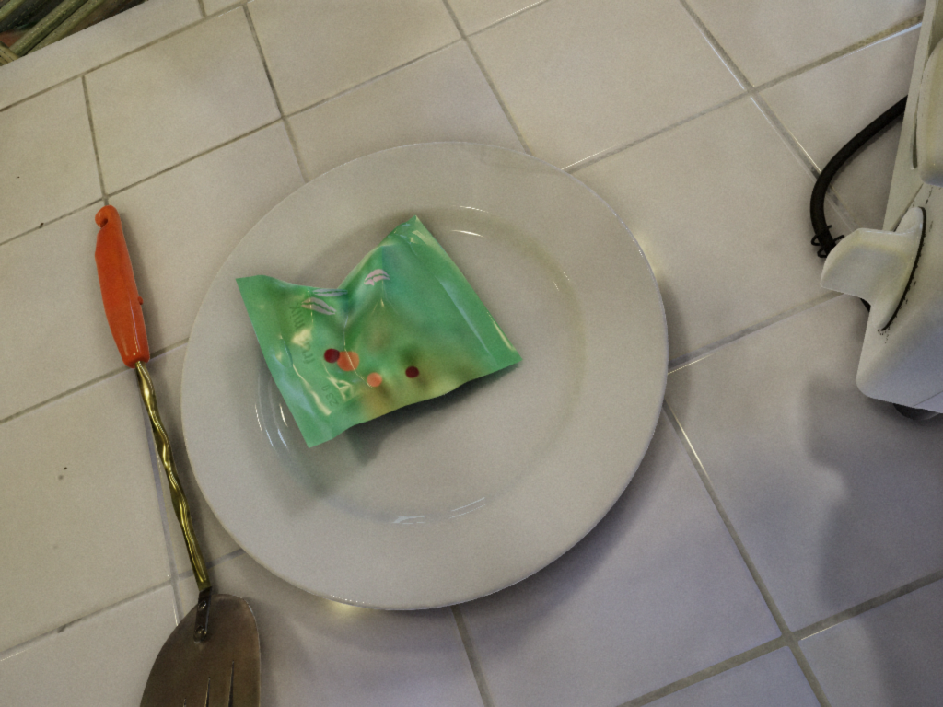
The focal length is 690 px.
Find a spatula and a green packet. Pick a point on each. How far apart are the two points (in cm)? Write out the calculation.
Spatula: at (204, 642), depth ≈ 27.7 cm
Green packet: at (355, 330), depth ≈ 29.3 cm
Difference in the image plane ≈ 13.8 cm
Depth difference = 29.3 - 27.7 = 1.6 cm
Total distance = √(difference in the image plane² + depth difference²) = √(13.8² + 1.6²) = 13.9 cm
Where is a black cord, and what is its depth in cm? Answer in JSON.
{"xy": [843, 155], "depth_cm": 31.2}
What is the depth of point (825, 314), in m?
0.292
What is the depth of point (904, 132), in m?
0.283
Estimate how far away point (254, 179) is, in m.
0.377
